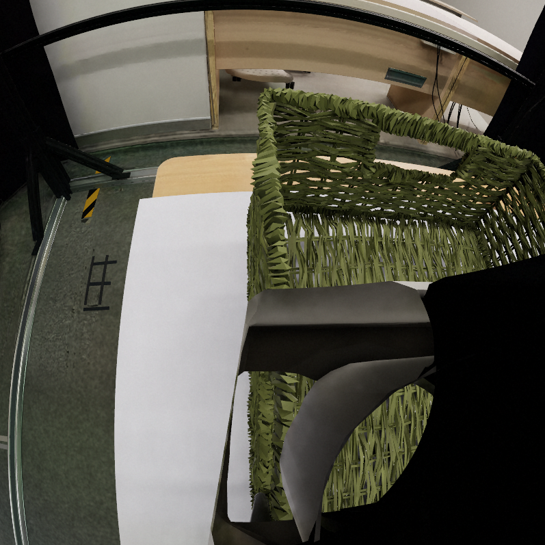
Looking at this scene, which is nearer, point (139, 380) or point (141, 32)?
point (139, 380)

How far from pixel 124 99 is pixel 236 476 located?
146.0 cm

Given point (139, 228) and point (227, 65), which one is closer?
point (139, 228)

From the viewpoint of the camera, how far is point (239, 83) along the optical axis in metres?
1.610

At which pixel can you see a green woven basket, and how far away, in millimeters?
[264, 239], 118 millimeters

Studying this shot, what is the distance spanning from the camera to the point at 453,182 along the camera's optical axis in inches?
8.68

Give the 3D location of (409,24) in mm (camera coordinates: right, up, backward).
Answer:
(458, 796, -653)

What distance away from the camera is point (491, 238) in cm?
25.7

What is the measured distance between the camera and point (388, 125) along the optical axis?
172 millimetres

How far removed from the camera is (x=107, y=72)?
939 millimetres

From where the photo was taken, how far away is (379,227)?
263mm

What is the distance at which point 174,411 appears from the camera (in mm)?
218

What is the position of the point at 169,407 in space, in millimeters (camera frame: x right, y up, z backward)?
(-84, -113, -219)

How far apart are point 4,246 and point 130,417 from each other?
4.441ft

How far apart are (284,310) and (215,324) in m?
0.242

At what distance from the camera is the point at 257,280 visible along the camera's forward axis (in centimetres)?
16.2

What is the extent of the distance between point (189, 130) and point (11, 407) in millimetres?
1449

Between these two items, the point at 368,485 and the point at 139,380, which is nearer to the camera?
the point at 368,485
